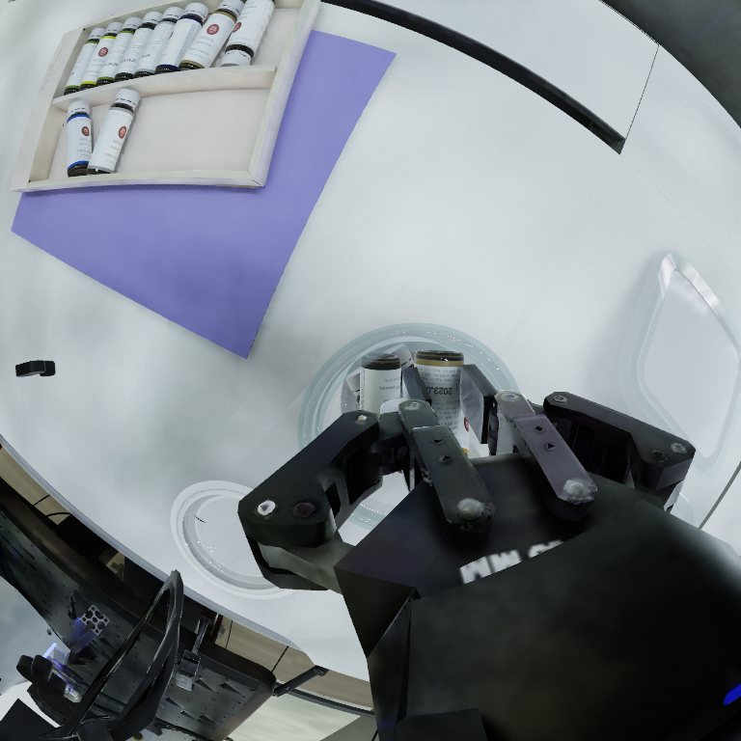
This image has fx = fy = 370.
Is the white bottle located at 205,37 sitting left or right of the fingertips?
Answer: left
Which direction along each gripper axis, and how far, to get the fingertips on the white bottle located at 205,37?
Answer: 156 millimetres left, then 242 millimetres up, then 107 millimetres forward
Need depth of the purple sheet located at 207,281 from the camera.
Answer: 247 millimetres
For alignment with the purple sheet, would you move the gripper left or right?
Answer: left
